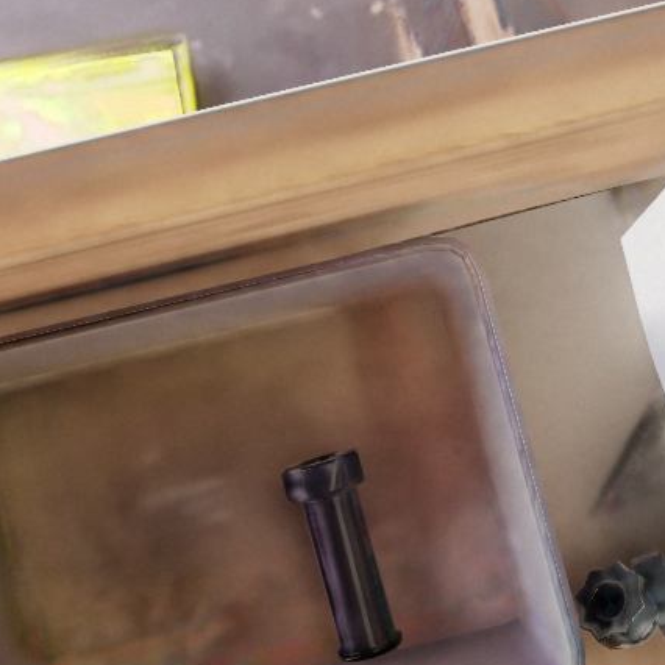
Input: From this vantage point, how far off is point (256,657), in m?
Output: roughly 0.272 m
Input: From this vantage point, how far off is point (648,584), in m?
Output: roughly 0.253 m
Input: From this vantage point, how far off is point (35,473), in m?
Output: roughly 0.277 m
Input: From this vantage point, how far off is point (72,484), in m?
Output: roughly 0.277 m
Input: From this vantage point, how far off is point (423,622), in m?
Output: roughly 0.271 m
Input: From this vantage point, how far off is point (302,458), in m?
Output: roughly 0.275 m
